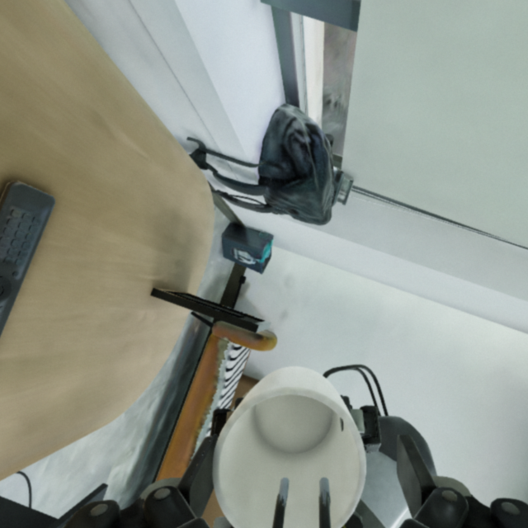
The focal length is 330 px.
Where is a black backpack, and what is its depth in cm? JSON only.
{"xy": [292, 173], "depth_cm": 98.7}
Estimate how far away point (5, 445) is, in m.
0.381
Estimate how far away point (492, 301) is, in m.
1.802
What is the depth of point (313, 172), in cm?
95.0
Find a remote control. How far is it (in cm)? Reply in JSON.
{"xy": [2, 283], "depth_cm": 30.0}
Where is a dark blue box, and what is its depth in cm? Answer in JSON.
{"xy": [250, 245], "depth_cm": 203.9}
